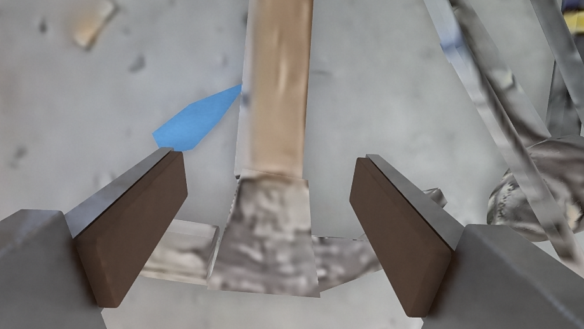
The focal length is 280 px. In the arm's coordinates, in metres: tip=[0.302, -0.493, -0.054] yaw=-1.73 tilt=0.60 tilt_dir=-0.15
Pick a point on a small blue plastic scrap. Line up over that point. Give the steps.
Small blue plastic scrap: at (176, 135)
Going straight down, the gripper lands at: (269, 185)
Gap right in the image ≈ -0.045 m
Gap up in the image ≈ 0.025 m
Image right, in the arm's axes = (cos(yaw), sin(yaw)) = (cos(-1.73), sin(-1.73)) = (-0.159, -0.987)
Image up, in the arm's axes = (-sin(yaw), cos(yaw)) = (0.987, -0.159)
Move = gap right · image right + gap up · image up = -0.045 · (-0.159, -0.987) + 0.025 · (0.987, -0.159) = (0.032, 0.040) m
New position = tip + move = (0.302, -0.493) + (0.032, 0.040) = (0.334, -0.453) m
Length of the move = √(0.032² + 0.040²) = 0.051 m
Already lined up (within 0.02 m)? 0.051 ≥ 0.02, so no
